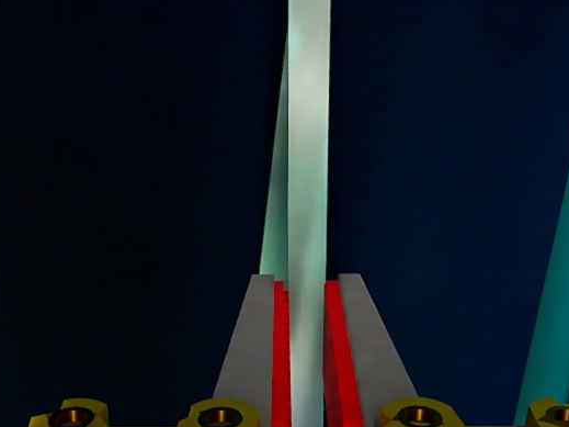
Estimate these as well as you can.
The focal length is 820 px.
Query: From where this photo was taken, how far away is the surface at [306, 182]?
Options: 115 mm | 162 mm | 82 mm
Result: 162 mm
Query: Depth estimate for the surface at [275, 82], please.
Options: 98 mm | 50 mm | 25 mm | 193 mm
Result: 193 mm
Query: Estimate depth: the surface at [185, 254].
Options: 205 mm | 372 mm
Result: 205 mm
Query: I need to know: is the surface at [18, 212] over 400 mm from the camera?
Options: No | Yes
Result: No
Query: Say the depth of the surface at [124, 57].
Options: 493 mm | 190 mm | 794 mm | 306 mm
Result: 190 mm
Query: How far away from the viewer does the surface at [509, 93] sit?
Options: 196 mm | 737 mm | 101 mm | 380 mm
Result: 196 mm
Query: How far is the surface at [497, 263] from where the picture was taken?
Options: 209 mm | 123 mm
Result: 209 mm
